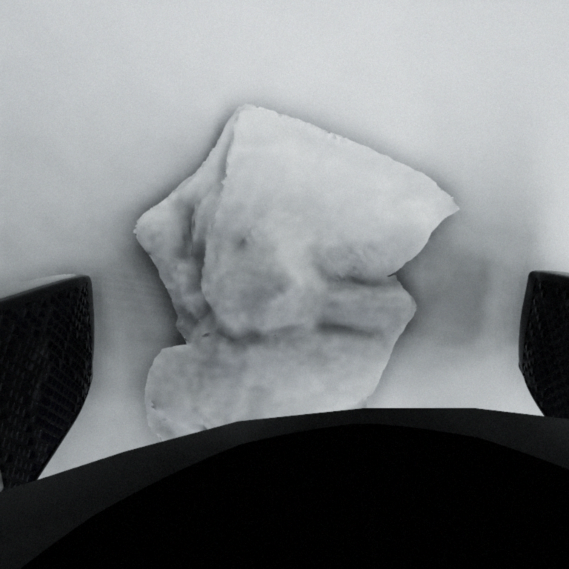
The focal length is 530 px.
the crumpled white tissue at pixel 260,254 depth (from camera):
9 cm.
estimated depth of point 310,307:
10 cm.
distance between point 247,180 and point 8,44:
6 cm.
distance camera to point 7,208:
11 cm.
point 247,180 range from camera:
9 cm.
